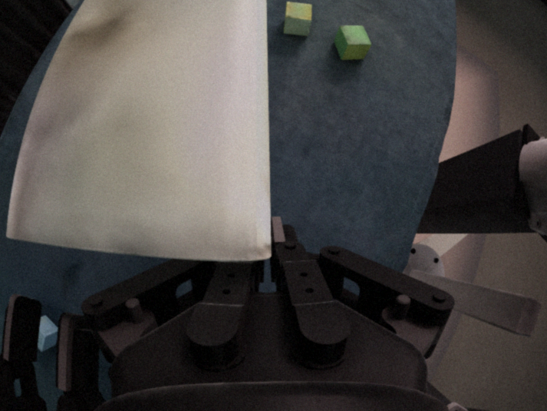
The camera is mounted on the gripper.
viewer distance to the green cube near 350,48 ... 29cm
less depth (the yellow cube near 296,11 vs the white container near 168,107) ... The white container
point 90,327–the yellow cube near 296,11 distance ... 38cm
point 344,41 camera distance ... 29cm
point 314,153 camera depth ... 31cm
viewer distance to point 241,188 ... 8cm
